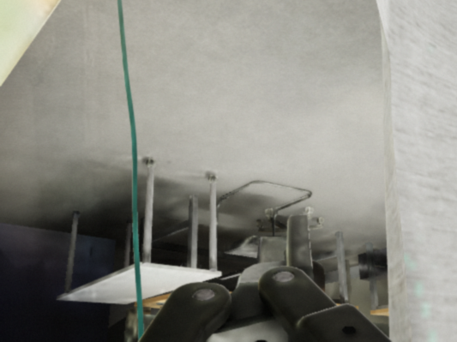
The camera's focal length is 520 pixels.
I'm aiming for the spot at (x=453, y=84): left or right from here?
Right.
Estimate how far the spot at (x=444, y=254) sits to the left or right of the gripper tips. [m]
Right by 0.023 metres.
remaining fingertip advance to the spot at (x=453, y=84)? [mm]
86 millimetres.
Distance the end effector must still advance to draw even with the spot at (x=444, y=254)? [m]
0.023 metres.
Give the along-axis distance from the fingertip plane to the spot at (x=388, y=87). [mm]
20 millimetres.
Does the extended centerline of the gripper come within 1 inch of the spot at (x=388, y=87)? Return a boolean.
False
